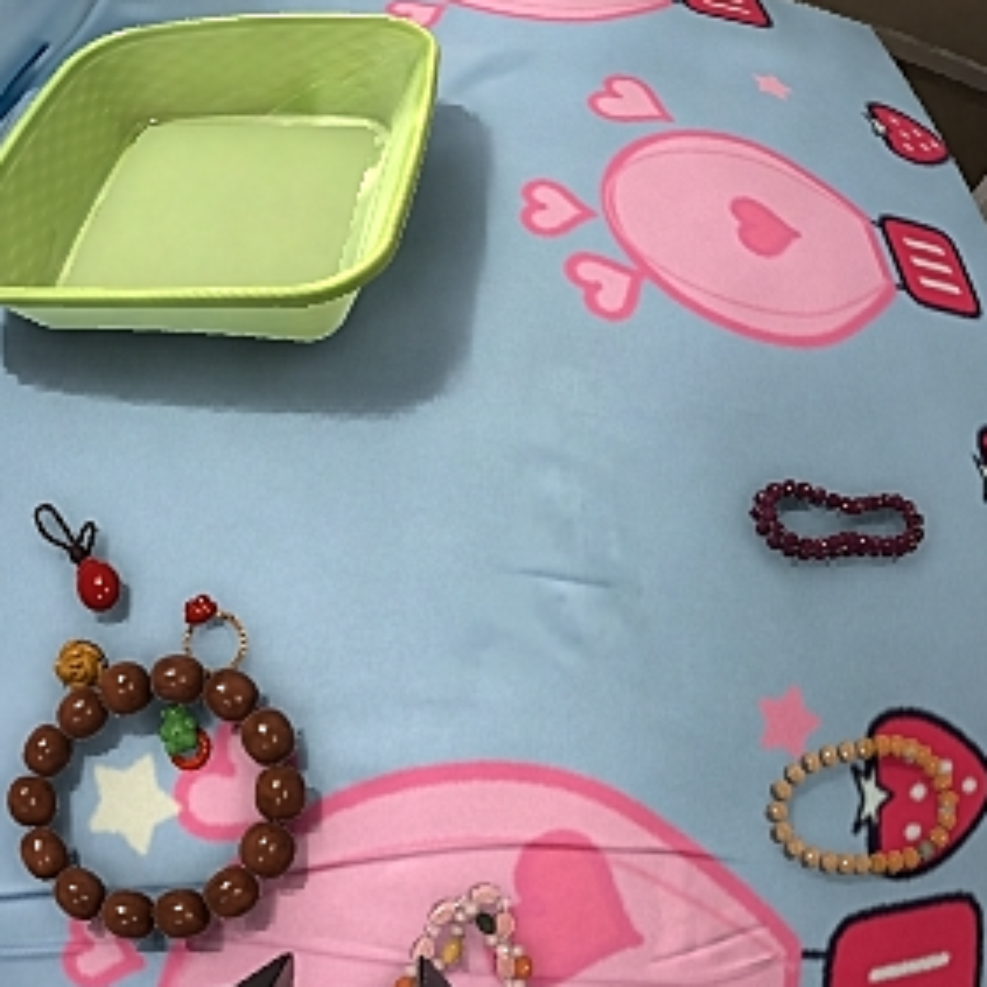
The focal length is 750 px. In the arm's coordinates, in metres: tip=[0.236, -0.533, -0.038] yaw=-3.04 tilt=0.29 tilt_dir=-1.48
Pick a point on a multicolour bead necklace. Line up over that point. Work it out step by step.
Multicolour bead necklace: at (456, 939)
Spot straight below the gripper: (368, 928)
Offset right in the picture ~ 0.028 m
Offset up in the picture ~ -0.003 m
Picture right, in the arm's axes = (cos(yaw), sin(yaw)) = (cos(-3.04), sin(-3.04)) = (-0.995, -0.101)
Picture up, in the arm's axes = (-sin(yaw), cos(yaw)) = (0.101, -0.995)
Move = offset right * picture right + offset up * picture up = 0.028 * (-0.995, -0.101) + (-0.003) * (0.101, -0.995) = (-0.028, 0.000) m
Goal = tip + move = (0.236, -0.533) + (-0.028, 0.000) = (0.208, -0.533) m
Length of the move = sqrt((-0.028)**2 + 0.000**2) = 0.028 m
Lined up before moving (within 0.02 m)? 0.028 >= 0.02, so no
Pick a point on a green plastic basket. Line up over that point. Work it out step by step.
Green plastic basket: at (267, 113)
Spot straight below the gripper: (368, 928)
Offset right in the picture ~ -0.058 m
Offset up in the picture ~ 0.360 m
Picture right, in the arm's axes = (cos(yaw), sin(yaw)) = (cos(-3.04), sin(-3.04)) = (-0.995, -0.101)
Picture up, in the arm's axes = (-sin(yaw), cos(yaw)) = (0.101, -0.995)
Move = offset right * picture right + offset up * picture up = -0.058 * (-0.995, -0.101) + 0.360 * (0.101, -0.995) = (0.094, -0.352) m
Goal = tip + move = (0.236, -0.533) + (0.094, -0.352) = (0.330, -0.885) m
Length of the move = sqrt(0.094**2 + (-0.352)**2) = 0.364 m
Lined up before moving (within 0.02 m)? 0.364 >= 0.02, so no
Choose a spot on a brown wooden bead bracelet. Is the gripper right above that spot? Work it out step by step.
Brown wooden bead bracelet: at (131, 911)
Spot straight below the gripper: (368, 928)
Offset right in the picture ~ -0.073 m
Offset up in the picture ~ 0.003 m
Picture right, in the arm's axes = (cos(yaw), sin(yaw)) = (cos(-3.04), sin(-3.04)) = (-0.995, -0.101)
Picture up, in the arm's axes = (-sin(yaw), cos(yaw)) = (0.101, -0.995)
Move = offset right * picture right + offset up * picture up = -0.073 * (-0.995, -0.101) + 0.003 * (0.101, -0.995) = (0.073, 0.004) m
Goal = tip + move = (0.236, -0.533) + (0.073, 0.004) = (0.309, -0.529) m
Length of the move = sqrt(0.073**2 + 0.004**2) = 0.073 m
Lined up (within 0.02 m)? 0.073 >= 0.02, so no
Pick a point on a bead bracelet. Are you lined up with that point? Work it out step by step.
Bead bracelet: at (824, 866)
Spot straight below the gripper: (368, 928)
Offset right in the picture ~ 0.154 m
Offset up in the picture ~ 0.010 m
Picture right, in the arm's axes = (cos(yaw), sin(yaw)) = (cos(-3.04), sin(-3.04)) = (-0.995, -0.101)
Picture up, in the arm's axes = (-sin(yaw), cos(yaw)) = (0.101, -0.995)
Move = offset right * picture right + offset up * picture up = 0.154 * (-0.995, -0.101) + 0.010 * (0.101, -0.995) = (-0.152, -0.026) m
Goal = tip + move = (0.236, -0.533) + (-0.152, -0.026) = (0.084, -0.559) m
Length of the move = sqrt((-0.152)**2 + (-0.026)**2) = 0.154 m
Lined up (within 0.02 m)? 0.154 >= 0.02, so no
